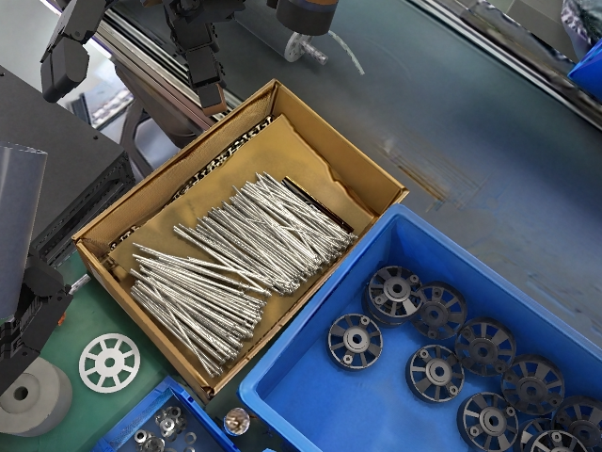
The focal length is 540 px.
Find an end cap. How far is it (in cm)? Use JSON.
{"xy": [470, 434], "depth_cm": 67.6}
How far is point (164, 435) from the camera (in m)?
0.654
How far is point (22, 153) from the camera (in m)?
0.361
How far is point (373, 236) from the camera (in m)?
0.633
